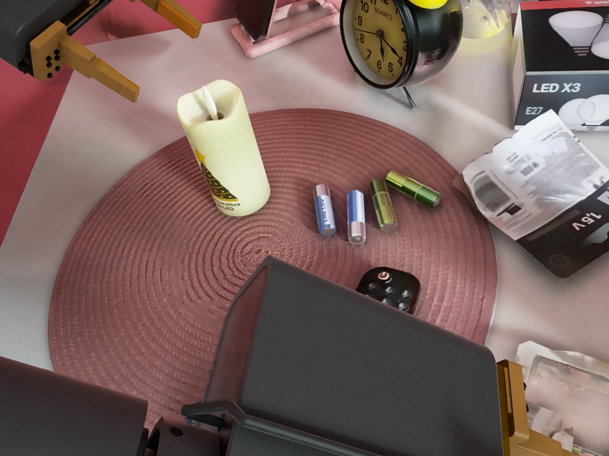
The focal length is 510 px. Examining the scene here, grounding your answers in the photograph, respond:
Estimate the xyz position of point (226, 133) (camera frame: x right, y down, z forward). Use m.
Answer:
(-0.059, -0.072, 0.389)

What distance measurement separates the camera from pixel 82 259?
45.7 cm

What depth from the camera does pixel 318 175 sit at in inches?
18.83

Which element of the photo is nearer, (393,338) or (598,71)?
(393,338)

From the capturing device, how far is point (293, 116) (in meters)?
0.538

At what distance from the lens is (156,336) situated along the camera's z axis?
0.395 metres

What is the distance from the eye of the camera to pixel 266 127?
0.533 meters

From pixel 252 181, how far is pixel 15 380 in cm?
32.8

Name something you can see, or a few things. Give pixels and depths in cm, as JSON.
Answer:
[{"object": "blue white battery", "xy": [322, 199], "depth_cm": 43.9}, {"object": "yellow black alarm clock", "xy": [425, 41], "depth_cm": 45.6}, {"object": "black phone", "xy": [255, 5], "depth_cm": 61.1}, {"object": "green battery", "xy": [420, 193], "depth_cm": 42.9}, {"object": "pink phone stand", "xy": [281, 12], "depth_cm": 66.5}, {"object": "unlit cream candle", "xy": [239, 163], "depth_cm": 41.4}]

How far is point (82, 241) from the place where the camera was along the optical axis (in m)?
0.471

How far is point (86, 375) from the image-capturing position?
1.257 ft

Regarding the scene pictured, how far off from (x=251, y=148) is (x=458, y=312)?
0.203 metres

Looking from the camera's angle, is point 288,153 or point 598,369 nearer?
point 598,369

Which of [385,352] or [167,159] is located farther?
[167,159]

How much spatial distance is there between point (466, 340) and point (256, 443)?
87mm

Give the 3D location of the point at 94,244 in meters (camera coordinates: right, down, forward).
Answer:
(-0.193, 0.015, 0.466)

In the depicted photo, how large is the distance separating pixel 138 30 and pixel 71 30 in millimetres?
374

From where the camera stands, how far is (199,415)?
13.8 centimetres
